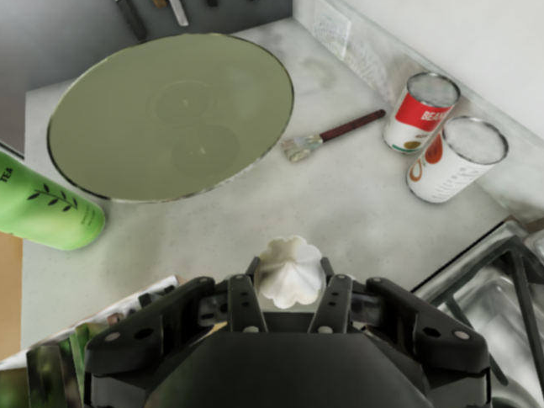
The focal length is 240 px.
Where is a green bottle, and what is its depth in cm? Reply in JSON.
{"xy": [73, 225], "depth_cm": 28.9}
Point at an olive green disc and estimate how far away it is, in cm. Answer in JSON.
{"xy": [208, 119], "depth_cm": 30.2}
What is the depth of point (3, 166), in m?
0.220
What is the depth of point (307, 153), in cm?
40.1
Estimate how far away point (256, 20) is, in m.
0.610
